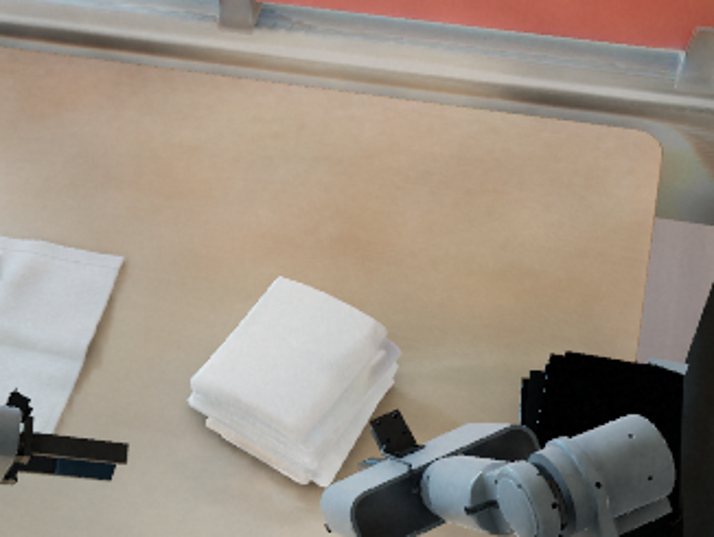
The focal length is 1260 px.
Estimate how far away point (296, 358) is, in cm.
130.6
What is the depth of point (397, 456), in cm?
101.3
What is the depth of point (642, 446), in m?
0.821
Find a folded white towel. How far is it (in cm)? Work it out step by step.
Location: (279, 375)
Edge pixels: (247, 409), (339, 300)
Size in the image = √((339 - 247)² + (409 - 300)²) = 143 px
Physical size ≈ 15.3 cm
Distance = focal length × physical size / size in the image = 1260 × 15.3 / 143 = 134.8 cm
